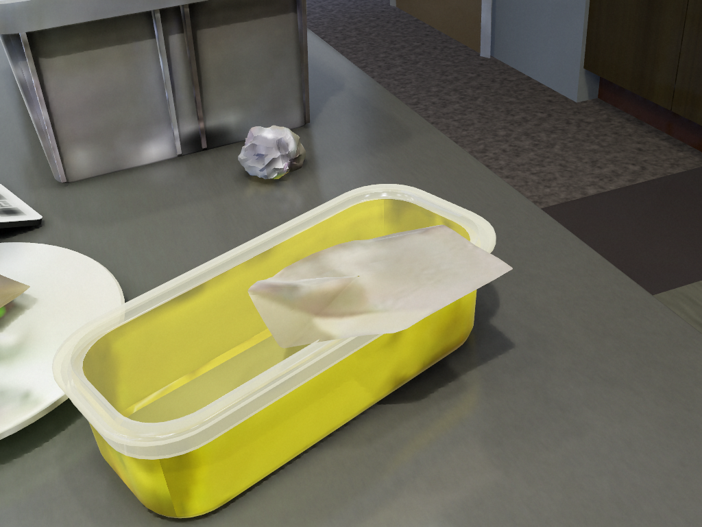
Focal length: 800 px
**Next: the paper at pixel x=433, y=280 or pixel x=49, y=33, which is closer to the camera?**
paper at pixel x=433, y=280

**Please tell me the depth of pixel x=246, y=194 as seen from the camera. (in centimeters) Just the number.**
65.9

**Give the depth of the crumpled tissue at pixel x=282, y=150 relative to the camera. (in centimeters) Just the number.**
66.5

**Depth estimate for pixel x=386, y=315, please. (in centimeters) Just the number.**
38.8

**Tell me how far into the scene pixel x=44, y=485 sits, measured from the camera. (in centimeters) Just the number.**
40.2

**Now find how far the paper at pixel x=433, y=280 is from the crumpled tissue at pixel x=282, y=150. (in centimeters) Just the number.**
29.8

